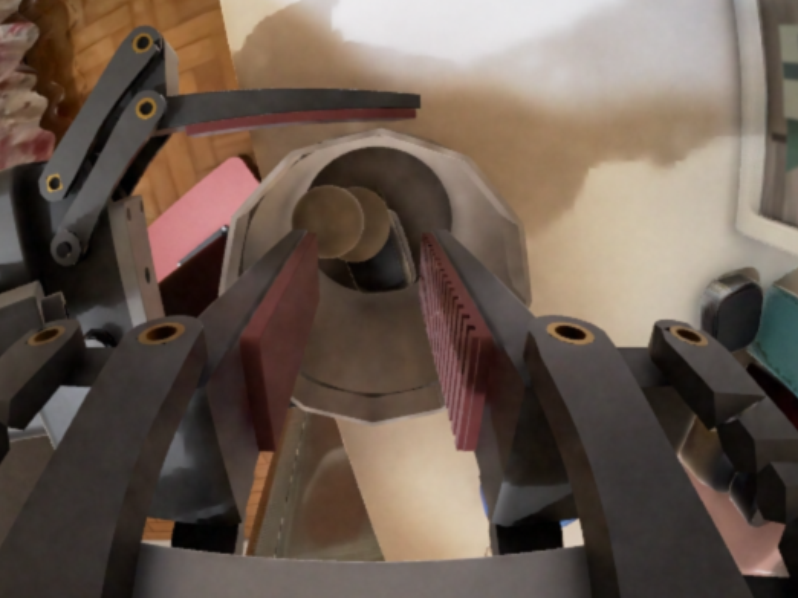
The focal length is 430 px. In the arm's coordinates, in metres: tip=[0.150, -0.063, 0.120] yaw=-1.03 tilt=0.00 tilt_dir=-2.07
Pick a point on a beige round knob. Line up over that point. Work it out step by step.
Beige round knob: at (360, 214)
Where the gripper would land: (369, 237)
Gap right in the image: about -0.003 m
Gap up in the image: about 0.012 m
Image right, in the arm's axes = (cos(yaw), sin(yaw)) = (cos(-1.03), sin(-1.03)) = (0.515, -0.857)
Image up, in the arm's axes = (-sin(yaw), cos(yaw)) = (0.857, 0.515)
Move = gap right * image right + gap up * image up = -0.003 * (0.515, -0.857) + 0.012 * (0.857, 0.515) = (0.009, 0.009) m
New position = tip + move = (0.150, -0.063) + (0.009, 0.009) = (0.159, -0.054) m
Distance to move = sqrt(0.009^2 + 0.009^2) = 0.013 m
Already lined up (within 0.02 m)? 0.013 < 0.02, so yes
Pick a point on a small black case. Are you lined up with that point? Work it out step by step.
Small black case: at (736, 300)
Where the gripper would land: (369, 237)
Gap right in the image: about 0.205 m
Gap up in the image: about -0.020 m
Image right, in the arm's axes = (cos(yaw), sin(yaw)) = (cos(-1.03), sin(-1.03)) = (0.515, -0.857)
Image up, in the arm's axes = (-sin(yaw), cos(yaw)) = (0.857, 0.515)
Move = gap right * image right + gap up * image up = 0.205 * (0.515, -0.857) + (-0.020) * (0.857, 0.515) = (0.088, -0.186) m
New position = tip + move = (0.150, -0.063) + (0.088, -0.186) = (0.238, -0.249) m
Distance to move = sqrt(0.088^2 + (-0.186)^2) = 0.206 m
Lined up (within 0.02 m)? 0.206 >= 0.02, so no
